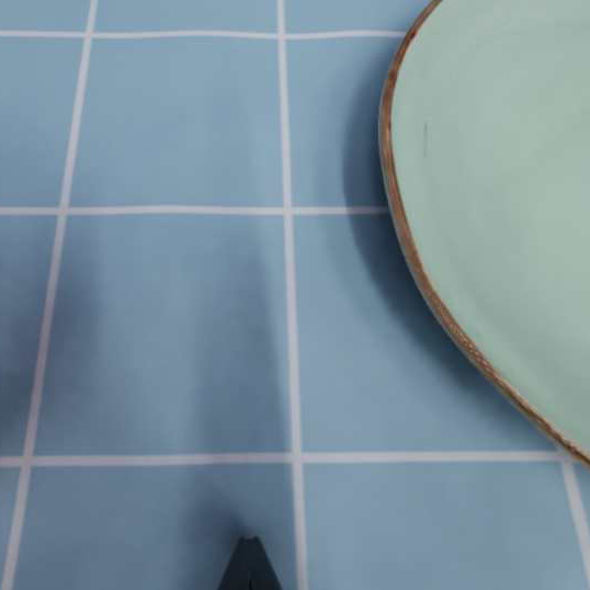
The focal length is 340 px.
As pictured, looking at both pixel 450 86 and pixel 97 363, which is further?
pixel 450 86

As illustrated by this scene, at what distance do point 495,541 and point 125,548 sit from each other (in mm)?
107

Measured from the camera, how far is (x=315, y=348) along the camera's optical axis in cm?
11.7

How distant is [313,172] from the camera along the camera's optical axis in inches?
5.03

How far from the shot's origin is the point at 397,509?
0.373 ft

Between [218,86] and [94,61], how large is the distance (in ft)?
0.175

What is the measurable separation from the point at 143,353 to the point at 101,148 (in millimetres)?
80

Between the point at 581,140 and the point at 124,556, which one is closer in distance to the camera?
the point at 124,556

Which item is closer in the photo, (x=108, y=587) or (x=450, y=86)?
(x=108, y=587)

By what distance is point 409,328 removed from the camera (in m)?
0.122

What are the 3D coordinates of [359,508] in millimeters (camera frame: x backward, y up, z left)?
(-111, -62, -17)

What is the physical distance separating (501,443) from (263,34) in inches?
6.95

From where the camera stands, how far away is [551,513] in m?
0.121

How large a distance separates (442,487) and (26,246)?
0.157 meters

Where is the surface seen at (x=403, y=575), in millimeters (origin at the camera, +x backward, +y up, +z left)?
(-111, -78, -28)

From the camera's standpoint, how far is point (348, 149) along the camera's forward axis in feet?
0.430

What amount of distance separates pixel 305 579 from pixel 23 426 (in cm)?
9.5

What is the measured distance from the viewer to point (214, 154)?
0.122m

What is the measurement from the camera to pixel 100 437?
0.333 ft

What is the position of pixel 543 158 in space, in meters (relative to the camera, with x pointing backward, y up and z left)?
(-0.132, 0.051, -0.087)

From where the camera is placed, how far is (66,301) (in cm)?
10.6
